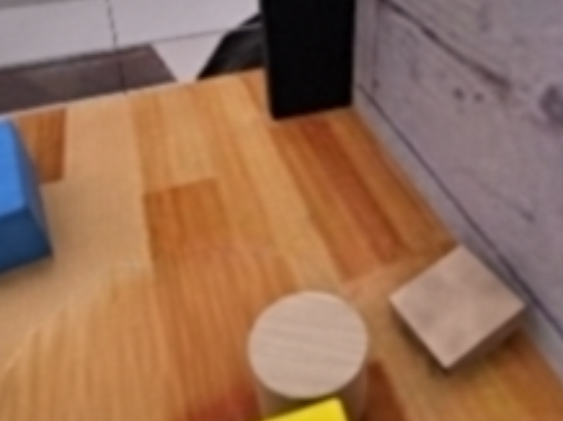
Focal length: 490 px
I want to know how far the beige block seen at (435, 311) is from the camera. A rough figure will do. Roughly 6 inches.
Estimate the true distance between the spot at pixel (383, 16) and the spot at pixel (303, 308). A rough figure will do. Roughly 5 inches.
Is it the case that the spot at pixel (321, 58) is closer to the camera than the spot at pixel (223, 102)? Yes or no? Yes.
